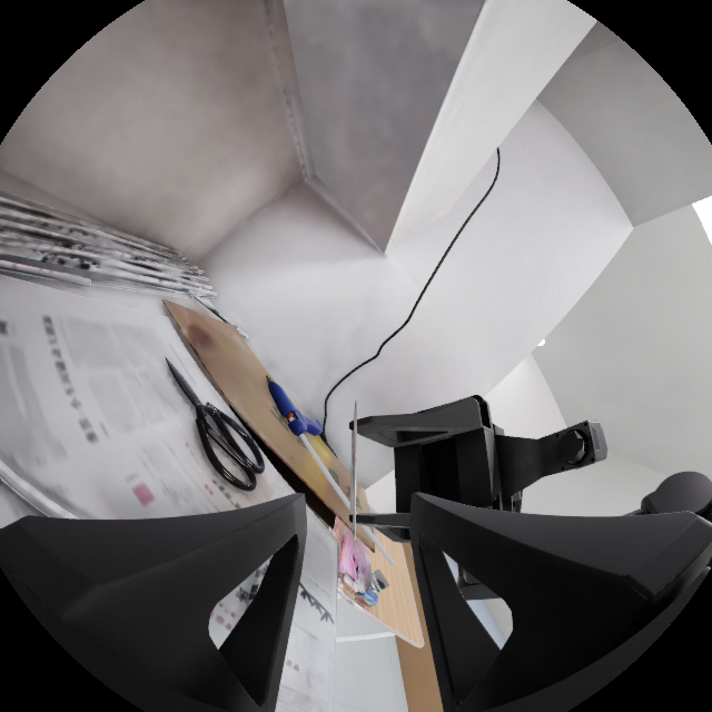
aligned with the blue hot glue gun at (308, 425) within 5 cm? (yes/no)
No
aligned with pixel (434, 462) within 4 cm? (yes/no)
No
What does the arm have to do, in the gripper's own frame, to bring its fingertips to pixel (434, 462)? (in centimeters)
The hand-frame displacement from the fingertips to pixel (434, 462) is 5.6 cm right, 3.2 cm down and 11.1 cm forward.
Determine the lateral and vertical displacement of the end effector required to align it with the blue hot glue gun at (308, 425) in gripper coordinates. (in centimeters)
The alignment correction needed for the blue hot glue gun at (308, 425) in the gripper's frame is 7.9 cm left and 7.7 cm down.
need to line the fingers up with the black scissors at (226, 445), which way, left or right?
Confirmed: left.
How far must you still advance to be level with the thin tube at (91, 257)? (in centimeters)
Something like 10.8 cm.
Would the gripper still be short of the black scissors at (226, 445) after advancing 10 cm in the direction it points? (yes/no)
Yes
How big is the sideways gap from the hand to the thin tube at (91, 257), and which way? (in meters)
0.262 m left to line up with the thin tube at (91, 257).
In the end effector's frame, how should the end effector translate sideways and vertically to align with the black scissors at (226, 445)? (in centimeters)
The in-plane displacement from the gripper axis to the black scissors at (226, 445) amounts to 12.7 cm left and 4.4 cm down.
